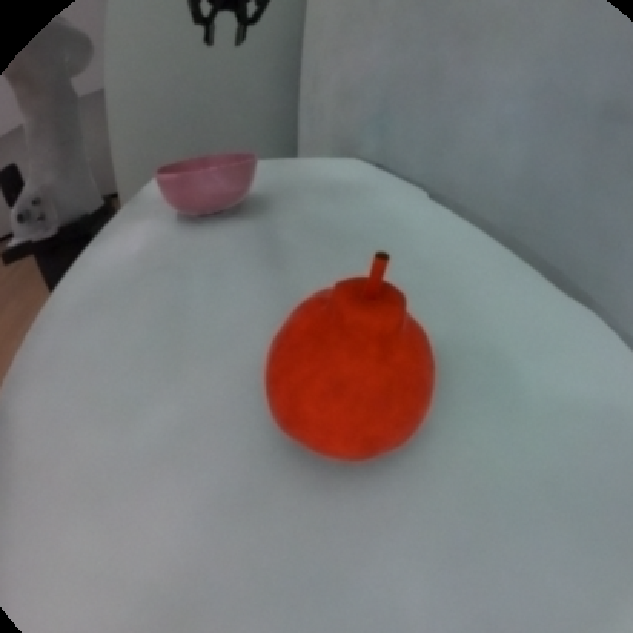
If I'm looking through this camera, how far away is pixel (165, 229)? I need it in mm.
355

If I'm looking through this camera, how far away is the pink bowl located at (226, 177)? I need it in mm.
330

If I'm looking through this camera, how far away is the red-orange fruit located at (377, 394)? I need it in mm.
100

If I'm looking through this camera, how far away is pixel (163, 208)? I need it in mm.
436

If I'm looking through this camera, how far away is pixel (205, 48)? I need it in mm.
1160

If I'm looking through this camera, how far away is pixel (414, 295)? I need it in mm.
239

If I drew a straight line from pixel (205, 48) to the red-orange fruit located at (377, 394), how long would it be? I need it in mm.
2037

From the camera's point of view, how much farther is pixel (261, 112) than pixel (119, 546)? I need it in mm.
1439

